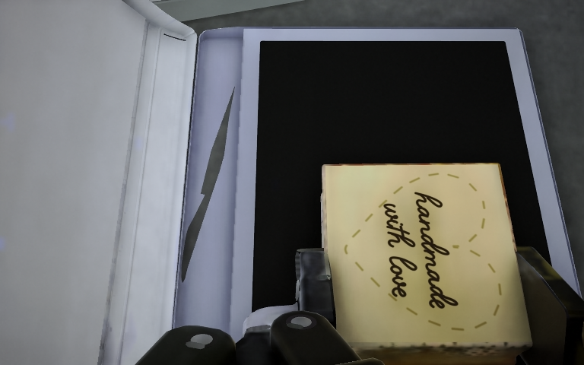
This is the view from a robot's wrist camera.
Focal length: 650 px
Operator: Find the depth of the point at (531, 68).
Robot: About 23.5 centimeters.
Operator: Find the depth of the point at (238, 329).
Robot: About 18.1 centimeters.
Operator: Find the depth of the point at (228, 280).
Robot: About 19.5 centimeters.
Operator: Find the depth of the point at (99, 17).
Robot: About 21.0 centimeters.
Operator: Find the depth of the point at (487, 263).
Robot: About 15.9 centimeters.
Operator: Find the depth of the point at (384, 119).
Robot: About 21.4 centimeters.
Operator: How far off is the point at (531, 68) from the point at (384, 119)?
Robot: About 6.4 centimeters.
